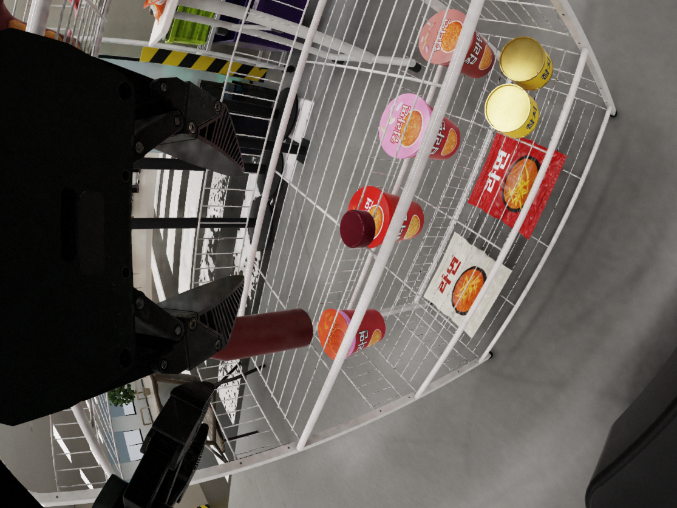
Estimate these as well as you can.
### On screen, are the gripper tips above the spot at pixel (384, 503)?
Yes

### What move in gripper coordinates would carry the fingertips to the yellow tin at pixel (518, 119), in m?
0.279 right / 0.153 up / 0.245 forward

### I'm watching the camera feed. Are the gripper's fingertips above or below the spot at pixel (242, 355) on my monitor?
Above

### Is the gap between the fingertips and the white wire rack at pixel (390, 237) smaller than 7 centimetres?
No

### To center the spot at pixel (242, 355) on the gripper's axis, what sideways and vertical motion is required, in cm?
6.3 left / 13.9 down

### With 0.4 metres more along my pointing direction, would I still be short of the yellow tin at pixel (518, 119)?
No

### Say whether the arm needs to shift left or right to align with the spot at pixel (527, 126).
right

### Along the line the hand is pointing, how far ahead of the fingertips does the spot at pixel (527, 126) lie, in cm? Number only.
24.8

